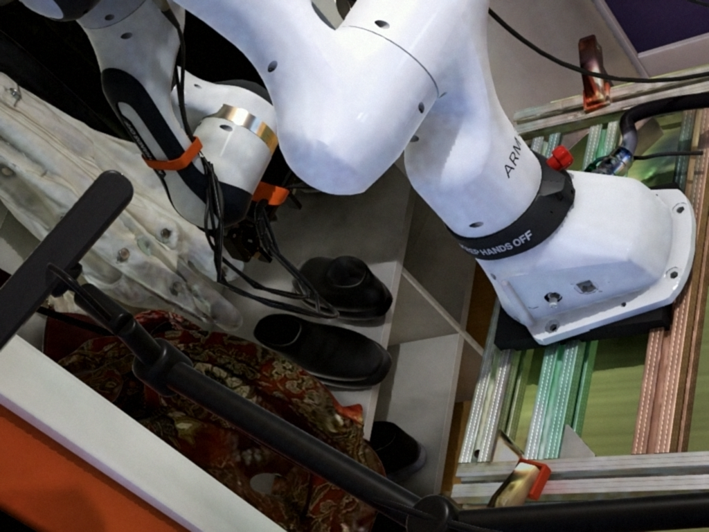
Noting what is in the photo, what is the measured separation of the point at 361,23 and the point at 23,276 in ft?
1.227

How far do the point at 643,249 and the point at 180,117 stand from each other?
59.8cm

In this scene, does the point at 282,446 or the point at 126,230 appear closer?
the point at 282,446

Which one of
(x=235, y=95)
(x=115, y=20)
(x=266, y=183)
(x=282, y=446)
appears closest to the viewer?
(x=282, y=446)

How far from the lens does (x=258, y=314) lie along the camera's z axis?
2240 millimetres

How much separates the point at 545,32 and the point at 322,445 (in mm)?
1494

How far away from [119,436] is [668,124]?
2.340 ft

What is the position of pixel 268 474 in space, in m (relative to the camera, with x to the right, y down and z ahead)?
(-0.133, 0.324, 2.002)

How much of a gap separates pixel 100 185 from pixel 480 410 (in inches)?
21.00

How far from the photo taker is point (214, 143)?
4.948ft

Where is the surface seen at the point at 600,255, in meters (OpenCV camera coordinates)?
(0.238, -0.010, 1.244)

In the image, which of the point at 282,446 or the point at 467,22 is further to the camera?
the point at 467,22

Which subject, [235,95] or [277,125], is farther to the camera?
[235,95]

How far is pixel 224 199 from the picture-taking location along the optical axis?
1.492 meters

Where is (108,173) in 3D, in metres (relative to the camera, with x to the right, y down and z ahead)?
(-0.184, -0.069, 0.963)

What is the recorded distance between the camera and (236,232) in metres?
1.720

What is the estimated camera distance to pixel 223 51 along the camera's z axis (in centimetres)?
208.2

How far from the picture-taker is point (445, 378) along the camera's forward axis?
2.207 meters

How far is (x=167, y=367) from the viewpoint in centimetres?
97.1

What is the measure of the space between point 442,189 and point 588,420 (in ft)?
0.940

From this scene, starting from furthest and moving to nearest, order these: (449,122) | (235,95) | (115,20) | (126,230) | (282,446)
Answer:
(126,230) → (235,95) → (115,20) → (449,122) → (282,446)

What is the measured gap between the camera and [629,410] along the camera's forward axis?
1.271m

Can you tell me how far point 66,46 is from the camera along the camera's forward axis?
1963 millimetres
